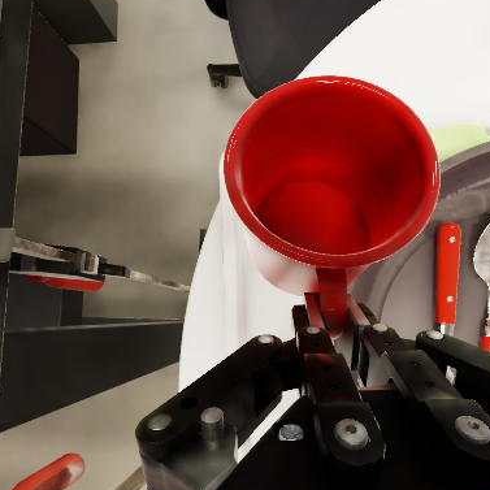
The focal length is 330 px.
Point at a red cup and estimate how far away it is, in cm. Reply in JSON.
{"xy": [324, 219], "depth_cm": 21.7}
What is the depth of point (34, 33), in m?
0.940
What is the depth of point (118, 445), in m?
1.050
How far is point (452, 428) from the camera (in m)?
0.070
